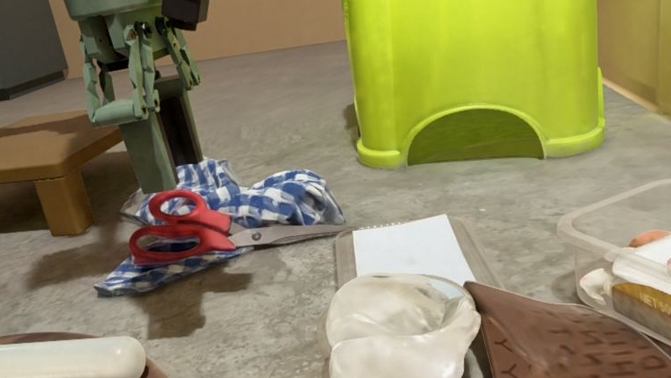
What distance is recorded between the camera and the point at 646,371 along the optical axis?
1.168 feet

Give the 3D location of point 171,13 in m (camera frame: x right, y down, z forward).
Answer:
(-0.101, -0.107, 0.393)

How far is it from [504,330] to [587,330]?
5.8cm

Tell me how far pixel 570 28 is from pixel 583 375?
1.564 feet

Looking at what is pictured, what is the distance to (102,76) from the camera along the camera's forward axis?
0.392 m

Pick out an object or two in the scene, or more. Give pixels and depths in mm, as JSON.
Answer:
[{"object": "red-handled scissors", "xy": [203, 215], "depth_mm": 627}, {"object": "white rolling pin", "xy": [117, 364], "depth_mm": 328}, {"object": "low wooden seat", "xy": [65, 198], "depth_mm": 720}]

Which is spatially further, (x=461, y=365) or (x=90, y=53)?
(x=90, y=53)

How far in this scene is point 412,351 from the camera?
1.066 feet

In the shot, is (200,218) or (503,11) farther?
(503,11)

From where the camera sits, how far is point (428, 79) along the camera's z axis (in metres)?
0.755

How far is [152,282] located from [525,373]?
0.345 meters

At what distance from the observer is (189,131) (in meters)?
0.454

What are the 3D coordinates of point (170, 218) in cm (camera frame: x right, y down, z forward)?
(-16.3, 3.0, 62.5)

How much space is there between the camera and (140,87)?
37.5 cm

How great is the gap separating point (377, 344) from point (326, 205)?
305mm

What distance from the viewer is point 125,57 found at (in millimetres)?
406

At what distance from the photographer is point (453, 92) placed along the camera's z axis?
0.749 m

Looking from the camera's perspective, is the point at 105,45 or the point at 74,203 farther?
the point at 74,203
